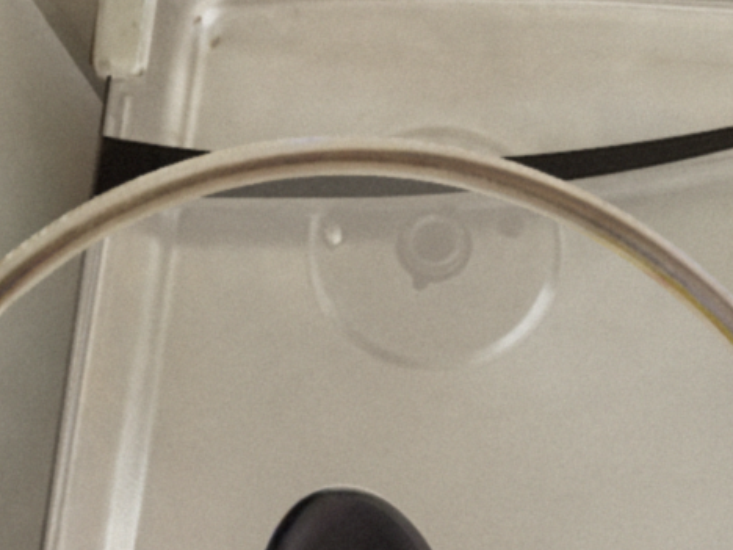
**Question:** How far is the spot at pixel (691, 275) from where the picture was taken?
A: 4.8 cm B: 9.8 cm C: 2.3 cm D: 20.2 cm
**Answer:** D: 20.2 cm

**Question:** Range to the spot at pixel (116, 21)?
A: 82.7 cm B: 174.0 cm C: 18.7 cm D: 39.4 cm
**Answer:** D: 39.4 cm

**Question:** I want to know how far the spot at pixel (675, 151) is from the spot at pixel (691, 275).
A: 9.0 cm B: 79.1 cm C: 38.4 cm D: 18.6 cm
**Answer:** D: 18.6 cm

**Question:** Find the distance between the spot at pixel (675, 151) and the camera.
A: 73.2 cm B: 142.2 cm C: 19.4 cm D: 37.7 cm
**Answer:** D: 37.7 cm

**Question:** What's the distance from my viewpoint to the spot at pixel (119, 210)?
A: 10.0 cm B: 20.5 cm
**Answer:** B: 20.5 cm

**Question:** Camera-to-spot at pixel (448, 151) range?
A: 9.4 cm B: 20.8 cm C: 4.3 cm D: 2.0 cm
**Answer:** B: 20.8 cm

**Question:** Nearer to camera: the spot at pixel (140, 46), or the spot at pixel (727, 303)?
A: the spot at pixel (140, 46) B: the spot at pixel (727, 303)
**Answer:** B: the spot at pixel (727, 303)

